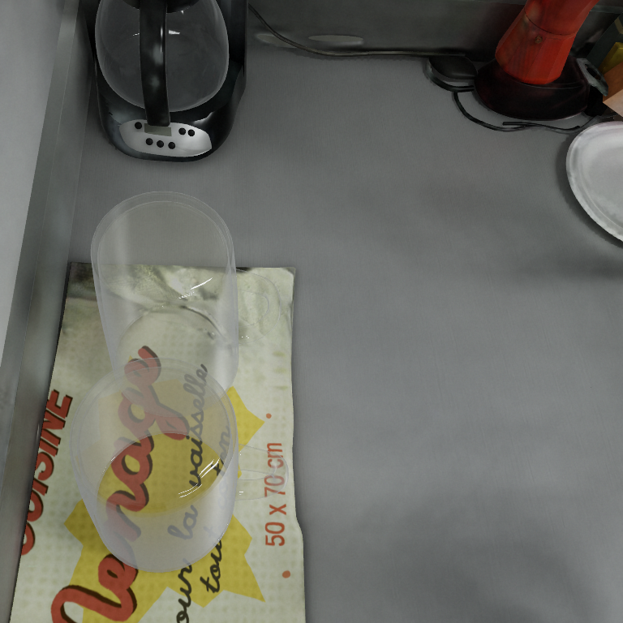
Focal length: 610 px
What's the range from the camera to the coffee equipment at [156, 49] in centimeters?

~63.8 centimeters

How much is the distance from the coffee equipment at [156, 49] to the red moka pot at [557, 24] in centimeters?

~52.4 centimeters

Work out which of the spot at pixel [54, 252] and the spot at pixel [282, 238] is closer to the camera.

The spot at pixel [54, 252]

